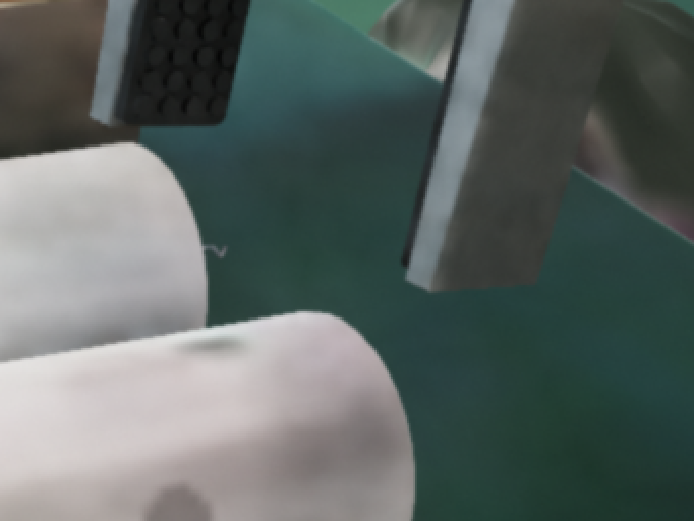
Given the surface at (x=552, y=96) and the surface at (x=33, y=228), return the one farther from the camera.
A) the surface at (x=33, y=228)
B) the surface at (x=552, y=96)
A)
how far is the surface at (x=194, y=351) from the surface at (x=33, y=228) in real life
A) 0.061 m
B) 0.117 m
A)
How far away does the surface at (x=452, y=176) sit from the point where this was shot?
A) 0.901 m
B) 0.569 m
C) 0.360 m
C)
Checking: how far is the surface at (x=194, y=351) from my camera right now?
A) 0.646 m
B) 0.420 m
B)
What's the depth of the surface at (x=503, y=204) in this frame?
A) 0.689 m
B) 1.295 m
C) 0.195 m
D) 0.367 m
D)
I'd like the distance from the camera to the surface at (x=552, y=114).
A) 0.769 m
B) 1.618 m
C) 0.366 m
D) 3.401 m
C)
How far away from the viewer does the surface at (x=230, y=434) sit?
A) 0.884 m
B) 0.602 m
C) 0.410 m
C)
